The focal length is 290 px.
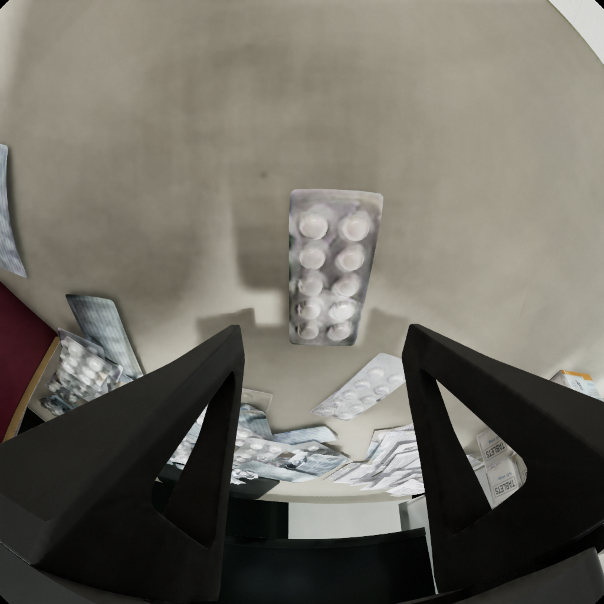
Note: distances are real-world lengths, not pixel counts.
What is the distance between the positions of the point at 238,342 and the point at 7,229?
0.138 meters

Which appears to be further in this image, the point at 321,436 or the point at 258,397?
the point at 321,436

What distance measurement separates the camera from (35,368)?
0.121m

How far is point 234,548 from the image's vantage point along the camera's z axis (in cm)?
26.9

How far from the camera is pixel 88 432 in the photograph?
0.027 meters

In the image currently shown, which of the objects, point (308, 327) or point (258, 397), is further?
point (258, 397)

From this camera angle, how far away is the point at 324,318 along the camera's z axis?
0.133 metres

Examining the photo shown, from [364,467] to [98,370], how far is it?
0.907 feet

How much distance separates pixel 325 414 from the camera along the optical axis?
19.3cm

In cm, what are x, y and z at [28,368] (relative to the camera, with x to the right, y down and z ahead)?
(-16.4, 4.0, 11.6)

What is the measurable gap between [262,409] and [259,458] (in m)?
0.067

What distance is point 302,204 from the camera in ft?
0.318

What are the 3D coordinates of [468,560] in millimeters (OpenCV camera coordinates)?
(37, 57, 38)

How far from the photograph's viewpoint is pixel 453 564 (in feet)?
0.139

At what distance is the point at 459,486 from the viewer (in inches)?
2.27

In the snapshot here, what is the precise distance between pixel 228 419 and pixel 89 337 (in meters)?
0.129

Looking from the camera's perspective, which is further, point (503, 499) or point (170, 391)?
point (503, 499)
